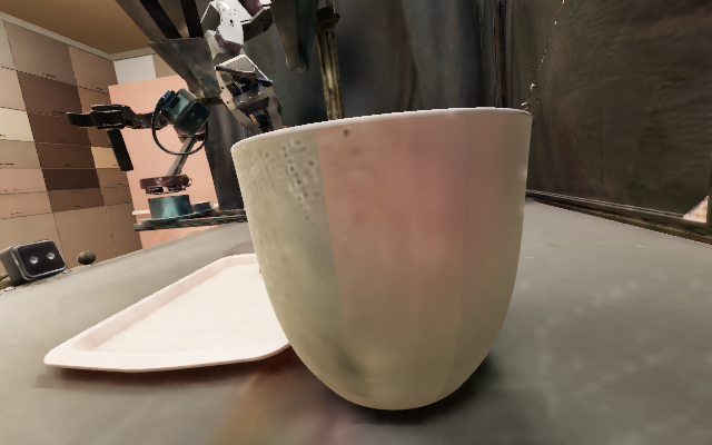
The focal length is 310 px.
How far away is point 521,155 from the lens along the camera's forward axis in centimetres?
10.0

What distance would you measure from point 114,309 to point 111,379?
0.422 ft

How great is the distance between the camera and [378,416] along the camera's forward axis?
121 mm

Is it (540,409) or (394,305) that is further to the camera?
(540,409)

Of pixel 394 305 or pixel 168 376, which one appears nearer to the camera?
pixel 394 305

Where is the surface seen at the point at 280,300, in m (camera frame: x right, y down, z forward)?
(-0.027, 0.029, 0.112)

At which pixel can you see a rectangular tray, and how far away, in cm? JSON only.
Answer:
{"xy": [210, 319], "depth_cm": 22.1}

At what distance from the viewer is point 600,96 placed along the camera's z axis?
464 millimetres

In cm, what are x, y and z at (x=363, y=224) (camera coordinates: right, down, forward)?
(0.2, 0.0, 8.7)

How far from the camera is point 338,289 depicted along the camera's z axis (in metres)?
0.094

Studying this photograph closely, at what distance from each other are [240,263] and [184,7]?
0.879 feet

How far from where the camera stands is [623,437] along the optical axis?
4.03 inches

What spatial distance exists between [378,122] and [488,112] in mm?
32

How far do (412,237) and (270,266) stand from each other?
0.053 metres

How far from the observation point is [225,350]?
0.527 feet

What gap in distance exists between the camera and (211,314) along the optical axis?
9.08 inches

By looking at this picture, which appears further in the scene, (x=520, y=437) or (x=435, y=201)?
(x=520, y=437)

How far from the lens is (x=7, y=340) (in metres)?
0.224
